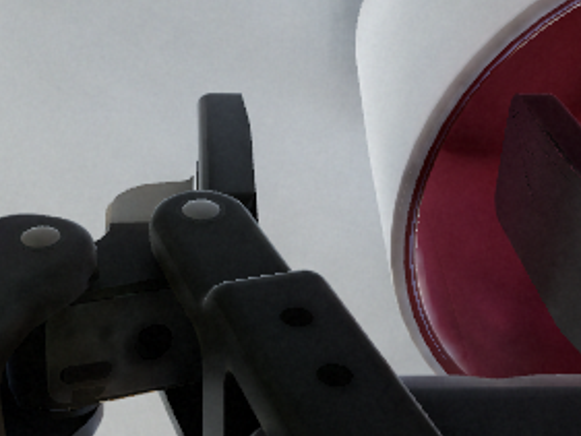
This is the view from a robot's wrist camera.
How far is the spot at [304, 286] from me, looking through this camera in m?
Answer: About 0.100 m
Is the spot at [112, 273] or the spot at [464, 368] the nearer one?
Answer: The spot at [112, 273]
please estimate depth for the spot at [189, 422]
I need it in m.
Answer: About 0.122 m
So how far away from us is the spot at [364, 54] in this picture in m?
Answer: About 0.223 m
Please estimate how far the spot at [354, 354] lies from the spot at [364, 54]. I need it in m.
Answer: About 0.141 m
The spot at [354, 354] is how far from the camera in m?
Answer: About 0.091 m
